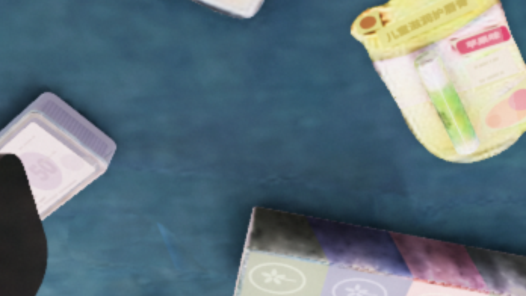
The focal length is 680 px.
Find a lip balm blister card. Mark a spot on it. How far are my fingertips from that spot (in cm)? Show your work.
Where the fingertips would meet: pixel (308, 192), depth ~ 9.7 cm
Lip balm blister card: pixel (452, 112), depth ~ 40.1 cm
Ahead = object depth - fingertip depth = 40.1 - 9.7 = 30.4 cm
Right of the fingertips ~ 7.4 cm
Down from the fingertips ~ -1.8 cm
Distance = sqrt(ahead**2 + right**2 + down**2) = sqrt(30.4**2 + 7.4**2 + (-1.8)**2) = 31.3 cm
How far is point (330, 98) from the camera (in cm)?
41.9
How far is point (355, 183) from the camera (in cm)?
45.8
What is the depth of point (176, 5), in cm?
38.6
